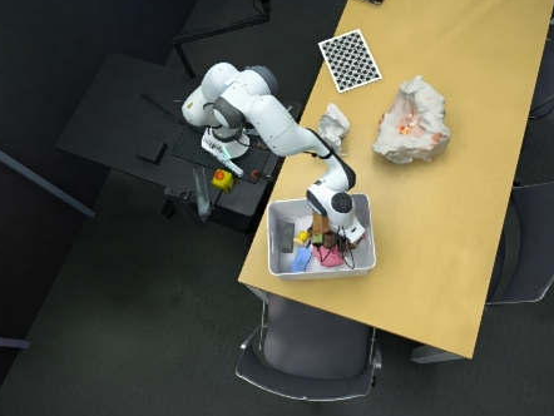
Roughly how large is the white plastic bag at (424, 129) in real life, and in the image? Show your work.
Real span ≈ 29.8 cm
Endpoints: (388, 109), (448, 143)
Apparent span = √((448 - 388)² + (143 - 109)²) = 69 px
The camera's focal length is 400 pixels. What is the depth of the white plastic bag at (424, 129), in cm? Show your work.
Distance = focal length × real span / apparent span = 400 × 29.8 / 69 = 172.8 cm
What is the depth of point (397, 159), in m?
1.678
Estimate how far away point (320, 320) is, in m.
1.759
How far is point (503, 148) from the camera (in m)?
1.645
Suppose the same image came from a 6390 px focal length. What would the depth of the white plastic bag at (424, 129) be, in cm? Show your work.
Distance = focal length × real span / apparent span = 6390 × 29.8 / 69 = 2759.7 cm
